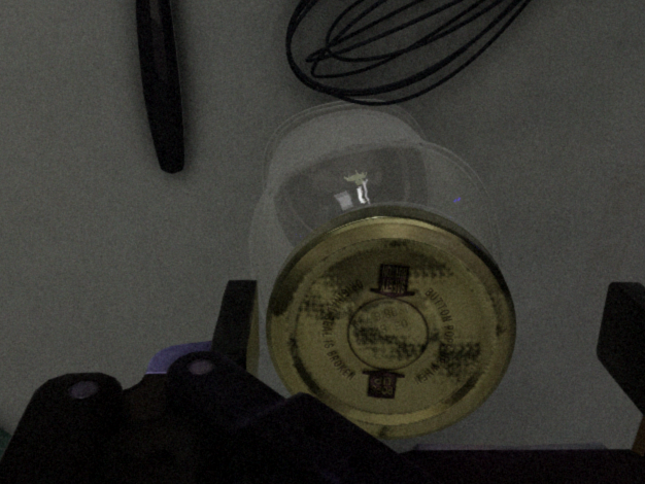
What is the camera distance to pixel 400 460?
8.2 centimetres

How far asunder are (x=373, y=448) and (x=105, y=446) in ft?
0.15

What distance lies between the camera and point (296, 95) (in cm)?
32.0

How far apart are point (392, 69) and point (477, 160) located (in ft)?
0.22

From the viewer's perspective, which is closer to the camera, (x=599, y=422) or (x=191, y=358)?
(x=191, y=358)

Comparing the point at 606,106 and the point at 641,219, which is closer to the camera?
the point at 606,106

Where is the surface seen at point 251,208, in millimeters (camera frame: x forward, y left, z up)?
(338, 37, 18)

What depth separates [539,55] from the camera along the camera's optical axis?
31.9 cm

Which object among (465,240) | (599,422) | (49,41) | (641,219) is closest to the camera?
(465,240)

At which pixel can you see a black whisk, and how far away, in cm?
(426, 41), 26.8 cm

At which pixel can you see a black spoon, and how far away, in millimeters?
(166, 106), 306 millimeters

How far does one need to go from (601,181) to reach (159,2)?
9.52 inches

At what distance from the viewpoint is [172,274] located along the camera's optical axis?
0.35 m

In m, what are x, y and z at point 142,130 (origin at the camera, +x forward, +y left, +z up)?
(0.322, 0.091, 0.057)

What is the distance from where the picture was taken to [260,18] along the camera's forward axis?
30.7 centimetres

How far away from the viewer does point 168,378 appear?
0.11m

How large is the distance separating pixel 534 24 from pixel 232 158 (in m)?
0.16

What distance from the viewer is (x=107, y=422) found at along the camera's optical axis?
10.0 cm

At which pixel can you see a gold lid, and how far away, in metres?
[426,292], 0.165 metres

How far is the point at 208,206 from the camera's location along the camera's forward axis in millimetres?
336
